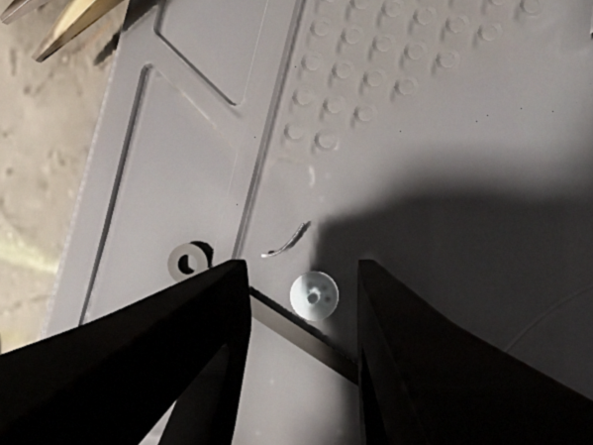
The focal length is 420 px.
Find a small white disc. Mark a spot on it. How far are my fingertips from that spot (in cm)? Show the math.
Where the fingertips would meet: pixel (303, 290), depth ~ 7.6 cm
Small white disc: pixel (311, 286), depth ~ 9.9 cm
Forward = object depth - fingertip depth = 9.9 - 7.6 = 2.3 cm
Right of the fingertips ~ 0.0 cm
Down from the fingertips ~ 0.5 cm
Total distance = sqrt(forward**2 + right**2 + down**2) = sqrt(2.3**2 + 0.0**2 + 0.5**2) = 2.4 cm
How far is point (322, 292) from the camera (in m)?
0.099
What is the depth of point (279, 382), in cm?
10.2
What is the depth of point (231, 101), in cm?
10.4
